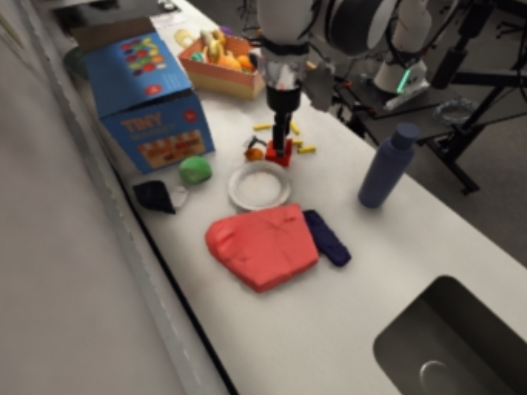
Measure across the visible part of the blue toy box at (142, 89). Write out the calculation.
Real span: about 19.3 cm
Opposite edges: (95, 106), (186, 75)
Span in pixels = sqrt((186 - 95)^2 + (106 - 75)^2) = 96 px
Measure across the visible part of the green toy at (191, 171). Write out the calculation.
Real span: about 7.4 cm
Opposite edges: (181, 177), (209, 163)
Span in pixels = sqrt((209 - 181)^2 + (177 - 163)^2) = 31 px
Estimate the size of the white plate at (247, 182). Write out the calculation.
Real span: about 15.9 cm
Opposite edges: (228, 191), (291, 178)
Span in pixels = sqrt((291 - 228)^2 + (191 - 178)^2) = 64 px
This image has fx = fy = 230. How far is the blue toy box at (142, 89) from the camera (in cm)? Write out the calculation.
Distance from the camera = focal length * real span / span in pixels = 230 * 19.3 / 96 = 46.2 cm
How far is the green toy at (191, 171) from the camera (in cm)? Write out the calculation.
Distance from the camera = focal length * real span / span in pixels = 230 * 7.4 / 31 = 54.9 cm
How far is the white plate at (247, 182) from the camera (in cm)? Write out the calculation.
Distance from the camera = focal length * real span / span in pixels = 230 * 15.9 / 64 = 57.1 cm
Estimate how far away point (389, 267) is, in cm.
49.1
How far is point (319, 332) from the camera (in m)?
0.423
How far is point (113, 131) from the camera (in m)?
0.478
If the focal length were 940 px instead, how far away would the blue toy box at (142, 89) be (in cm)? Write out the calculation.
Distance from the camera = focal length * real span / span in pixels = 940 * 19.3 / 96 = 189.0 cm
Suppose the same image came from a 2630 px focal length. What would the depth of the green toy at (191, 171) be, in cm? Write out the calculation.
Distance from the camera = focal length * real span / span in pixels = 2630 * 7.4 / 31 = 627.8 cm
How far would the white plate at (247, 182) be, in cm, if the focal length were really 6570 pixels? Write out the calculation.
Distance from the camera = focal length * real span / span in pixels = 6570 * 15.9 / 64 = 1632.2 cm
